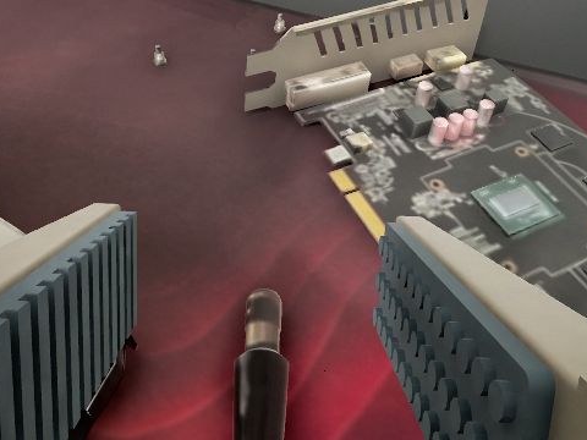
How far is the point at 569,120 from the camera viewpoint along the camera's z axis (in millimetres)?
255

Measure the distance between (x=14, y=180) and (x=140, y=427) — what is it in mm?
114

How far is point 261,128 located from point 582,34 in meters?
0.197

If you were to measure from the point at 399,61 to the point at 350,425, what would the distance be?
168mm

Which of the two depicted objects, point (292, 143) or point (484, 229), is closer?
point (484, 229)

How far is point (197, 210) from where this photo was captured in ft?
0.718

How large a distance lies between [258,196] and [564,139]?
0.131 metres

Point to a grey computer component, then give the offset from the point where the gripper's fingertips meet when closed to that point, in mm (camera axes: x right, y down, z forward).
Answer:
(580, 232), offset (112, -4, 119)

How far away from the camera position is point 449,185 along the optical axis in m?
0.229

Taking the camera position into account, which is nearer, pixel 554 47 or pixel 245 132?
pixel 245 132

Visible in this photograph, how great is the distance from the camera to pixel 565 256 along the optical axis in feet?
0.684

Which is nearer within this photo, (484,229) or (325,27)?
(484,229)

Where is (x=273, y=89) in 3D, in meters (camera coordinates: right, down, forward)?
(-0.009, -0.056, 0.251)

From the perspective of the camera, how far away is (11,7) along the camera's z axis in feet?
0.988

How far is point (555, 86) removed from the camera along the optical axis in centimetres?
28.4

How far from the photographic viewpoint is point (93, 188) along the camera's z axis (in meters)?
0.223

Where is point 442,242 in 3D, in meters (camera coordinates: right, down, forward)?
(0.020, 0.003, 0.078)

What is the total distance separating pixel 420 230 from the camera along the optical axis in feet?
0.279
